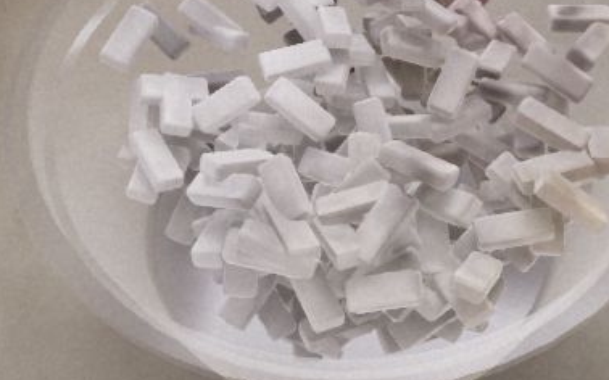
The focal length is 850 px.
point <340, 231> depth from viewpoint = 14.9 cm.
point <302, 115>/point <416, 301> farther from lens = Point <302, 115>.
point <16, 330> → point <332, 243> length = 8.8 cm.
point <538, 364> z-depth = 18.4 cm.
